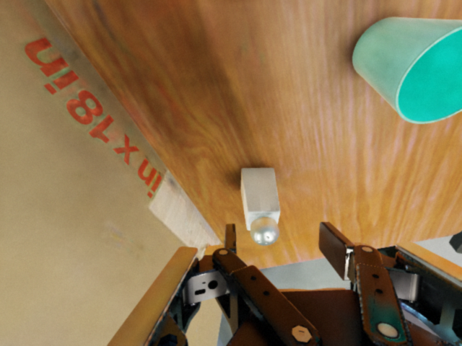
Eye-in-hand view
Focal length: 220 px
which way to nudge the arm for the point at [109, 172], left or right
left

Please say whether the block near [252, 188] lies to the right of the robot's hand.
no

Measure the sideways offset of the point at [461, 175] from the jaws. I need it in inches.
right by 8.9 in

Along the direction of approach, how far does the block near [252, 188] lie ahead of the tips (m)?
approx. 0.050 m

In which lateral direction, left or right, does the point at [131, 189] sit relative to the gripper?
left

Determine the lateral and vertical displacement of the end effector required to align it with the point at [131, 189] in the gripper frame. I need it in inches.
left by 5.3 in / up by 0.8 in

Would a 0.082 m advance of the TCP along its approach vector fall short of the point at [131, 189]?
no

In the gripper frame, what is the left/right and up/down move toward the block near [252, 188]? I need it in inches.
left by 0.5 in / up by 0.8 in

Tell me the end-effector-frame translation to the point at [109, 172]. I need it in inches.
left by 5.7 in / up by 1.5 in / forward by 1.5 in

